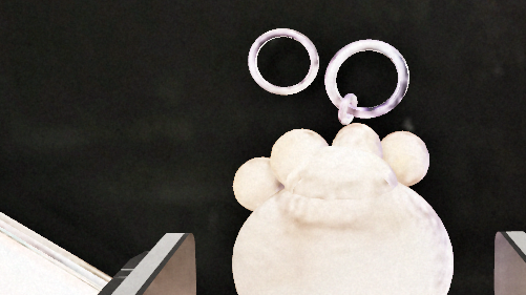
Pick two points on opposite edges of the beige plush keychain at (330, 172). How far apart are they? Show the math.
Physical span ≈ 6.2 cm
Opposite edges: (236, 172), (426, 172)
Span in pixels = 426 - 236 = 190 px
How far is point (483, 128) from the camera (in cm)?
17.5
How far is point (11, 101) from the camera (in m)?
0.177
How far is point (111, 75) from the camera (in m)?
0.175
